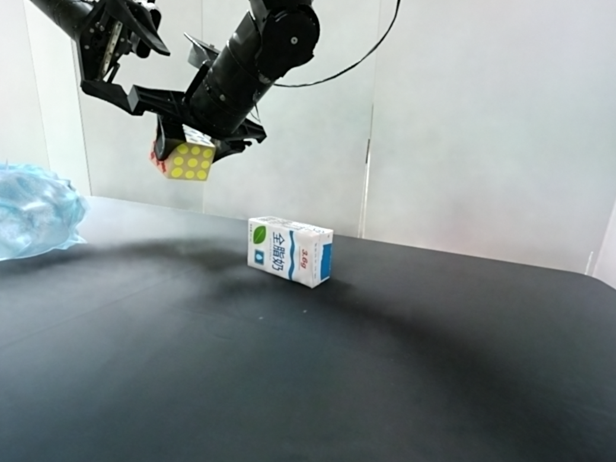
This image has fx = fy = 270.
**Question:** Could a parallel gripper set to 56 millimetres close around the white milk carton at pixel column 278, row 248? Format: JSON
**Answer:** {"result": false}

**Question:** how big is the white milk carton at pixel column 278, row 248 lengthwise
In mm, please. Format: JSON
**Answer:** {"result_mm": 112}

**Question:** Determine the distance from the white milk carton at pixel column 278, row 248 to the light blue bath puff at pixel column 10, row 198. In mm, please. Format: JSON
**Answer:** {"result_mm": 294}

